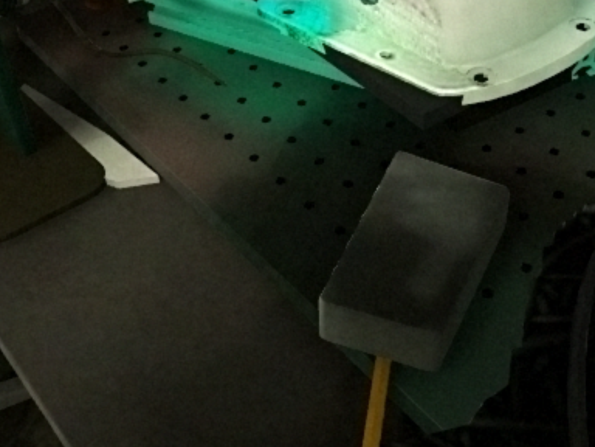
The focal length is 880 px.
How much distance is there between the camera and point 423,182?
0.417 metres

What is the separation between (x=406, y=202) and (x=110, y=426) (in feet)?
0.537

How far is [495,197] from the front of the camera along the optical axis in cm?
40.6

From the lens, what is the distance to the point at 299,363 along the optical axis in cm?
39.5

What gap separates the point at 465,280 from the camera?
0.365m

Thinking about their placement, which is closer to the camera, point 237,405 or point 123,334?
point 237,405

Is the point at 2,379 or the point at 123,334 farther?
the point at 2,379

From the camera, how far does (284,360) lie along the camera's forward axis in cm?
39.7

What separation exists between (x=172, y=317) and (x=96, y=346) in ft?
0.121

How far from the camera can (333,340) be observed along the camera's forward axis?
0.368 meters

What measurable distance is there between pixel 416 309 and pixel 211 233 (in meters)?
0.148

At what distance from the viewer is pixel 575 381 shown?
0.341 m

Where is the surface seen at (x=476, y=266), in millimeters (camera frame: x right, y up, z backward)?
(77, -18, -375)

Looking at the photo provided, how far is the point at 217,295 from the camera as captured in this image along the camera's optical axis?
42.9cm

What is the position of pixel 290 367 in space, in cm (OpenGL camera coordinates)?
(-0.3, -6.4, -39.4)

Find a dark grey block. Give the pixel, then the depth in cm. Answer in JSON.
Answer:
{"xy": [422, 297], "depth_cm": 35.6}

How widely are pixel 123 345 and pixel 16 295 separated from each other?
0.067 m
